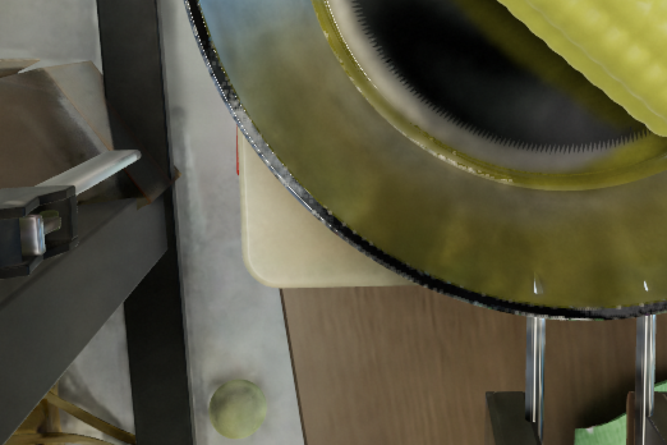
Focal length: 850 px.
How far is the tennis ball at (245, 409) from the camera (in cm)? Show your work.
Actual size ≈ 6.5 cm
Opposite edges: (208, 409), (267, 409)
Size in the image = 267 - 208 = 59 px
Distance from the camera = focal length * actual size / size in the image = 850 * 6.5 / 59 = 93.6 cm
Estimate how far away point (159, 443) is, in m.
0.949
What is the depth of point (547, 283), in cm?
14.5
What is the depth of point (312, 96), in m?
0.146
